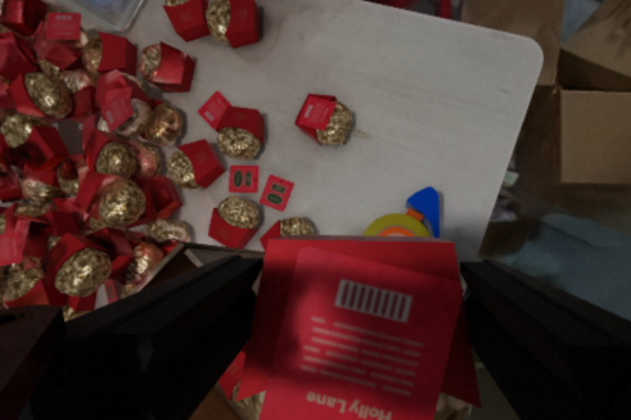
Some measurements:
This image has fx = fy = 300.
The range from the camera to the tag at pixel [274, 185] is 21.2 inches.
The red box at pixel [75, 260] measures 3.6 inches across.
A straight line from the tag at pixel [274, 185] to the red box at pixel [75, 260] would be 12.0 inches long.
